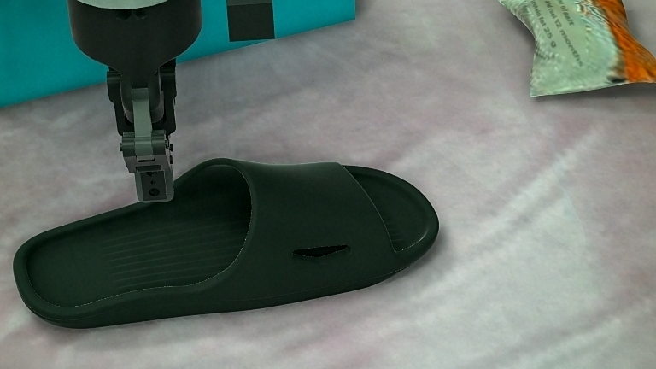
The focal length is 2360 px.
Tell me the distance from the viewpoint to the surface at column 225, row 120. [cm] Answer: It's 164 cm away.
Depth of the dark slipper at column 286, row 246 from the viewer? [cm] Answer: Around 148 cm.
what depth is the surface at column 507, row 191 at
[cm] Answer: 160 cm from the camera.
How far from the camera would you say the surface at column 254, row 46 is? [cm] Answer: Estimated at 171 cm.
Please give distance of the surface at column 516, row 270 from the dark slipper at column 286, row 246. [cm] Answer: 16 cm or so.
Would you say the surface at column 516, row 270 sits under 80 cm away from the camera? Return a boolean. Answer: False
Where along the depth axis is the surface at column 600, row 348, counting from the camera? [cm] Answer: I'd estimate 149 cm.
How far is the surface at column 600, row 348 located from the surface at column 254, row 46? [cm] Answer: Around 37 cm, point to point.
